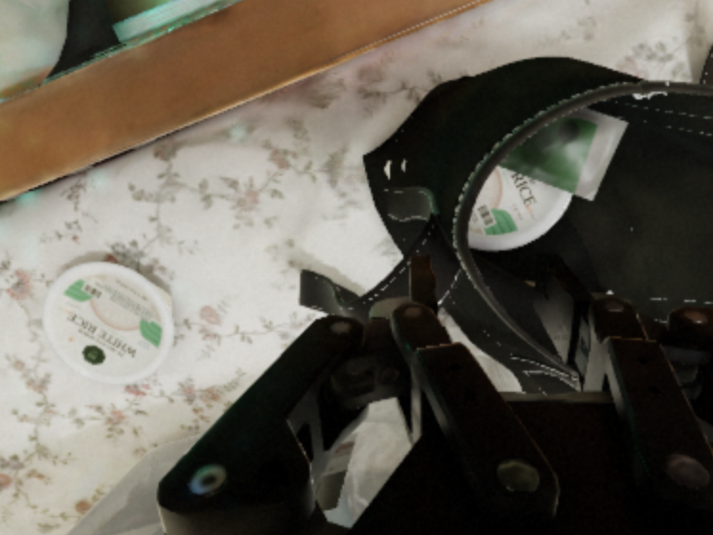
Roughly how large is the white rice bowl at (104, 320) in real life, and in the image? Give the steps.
Actual size ≈ 13.8 cm
Edge pixels: (42, 323), (173, 323)
Apparent size = 173 - 42 = 131 px
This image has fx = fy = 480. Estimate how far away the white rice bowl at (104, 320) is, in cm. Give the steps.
Distance = focal length × actual size / apparent size = 480 × 13.8 / 131 = 50.6 cm
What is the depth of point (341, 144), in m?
0.487
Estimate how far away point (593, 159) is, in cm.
38.4
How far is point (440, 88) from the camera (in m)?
0.422
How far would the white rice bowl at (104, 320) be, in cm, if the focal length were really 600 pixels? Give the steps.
Distance = focal length × actual size / apparent size = 600 × 13.8 / 131 = 63.2 cm
